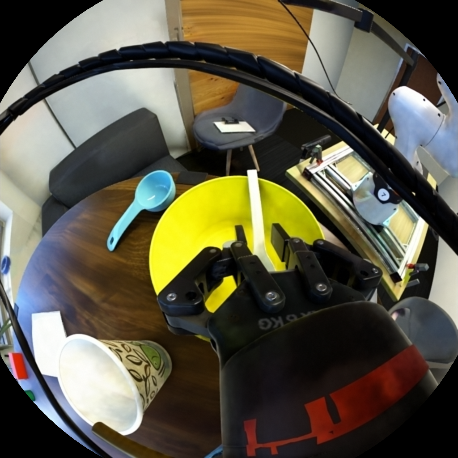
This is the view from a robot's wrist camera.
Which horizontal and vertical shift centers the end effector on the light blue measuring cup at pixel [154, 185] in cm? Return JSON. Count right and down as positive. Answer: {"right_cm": -14.0, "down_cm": -3.1}
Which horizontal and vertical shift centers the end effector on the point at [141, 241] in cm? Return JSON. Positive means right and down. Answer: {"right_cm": -15.1, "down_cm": 3.9}
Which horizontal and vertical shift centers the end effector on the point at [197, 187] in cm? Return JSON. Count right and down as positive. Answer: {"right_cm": -6.0, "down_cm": -3.7}
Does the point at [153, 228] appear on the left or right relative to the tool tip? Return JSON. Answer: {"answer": "left"}
